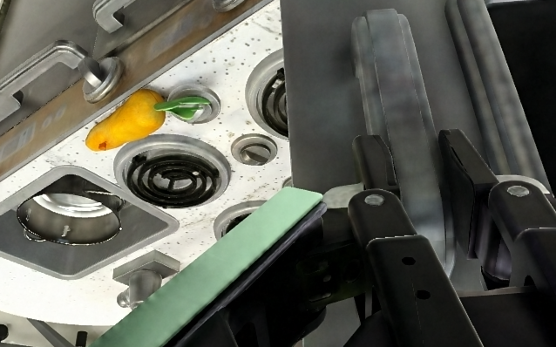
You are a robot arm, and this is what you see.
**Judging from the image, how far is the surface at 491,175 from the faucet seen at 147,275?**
about 764 mm

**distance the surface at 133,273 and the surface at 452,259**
about 753 mm

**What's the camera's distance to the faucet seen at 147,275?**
about 844 mm

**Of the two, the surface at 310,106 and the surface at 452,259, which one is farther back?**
the surface at 310,106

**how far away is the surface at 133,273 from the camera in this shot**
about 850 mm

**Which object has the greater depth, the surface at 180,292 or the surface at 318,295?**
the surface at 318,295

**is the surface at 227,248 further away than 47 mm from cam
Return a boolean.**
true

